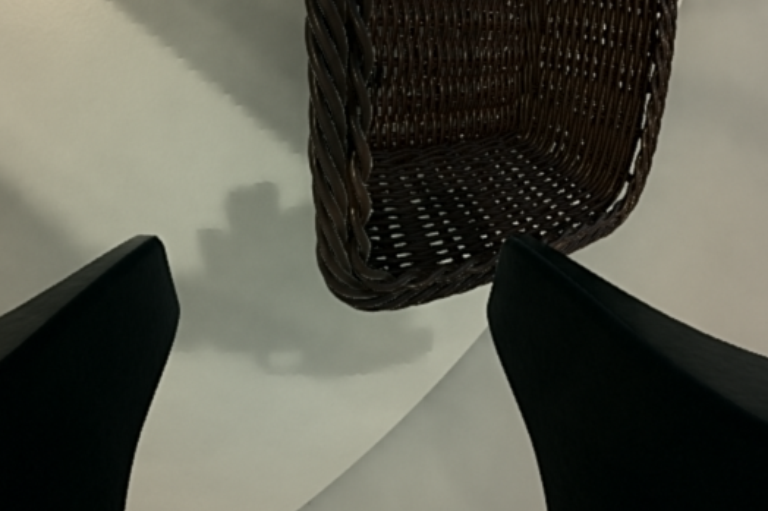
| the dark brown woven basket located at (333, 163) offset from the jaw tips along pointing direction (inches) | 1.5 |
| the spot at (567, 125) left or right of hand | right |
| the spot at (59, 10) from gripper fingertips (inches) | 6.6 |
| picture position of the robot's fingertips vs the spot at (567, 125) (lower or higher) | lower |
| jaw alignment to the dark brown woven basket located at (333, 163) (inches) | left 0.1, up 0.5 |
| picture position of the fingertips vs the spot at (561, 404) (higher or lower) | higher |
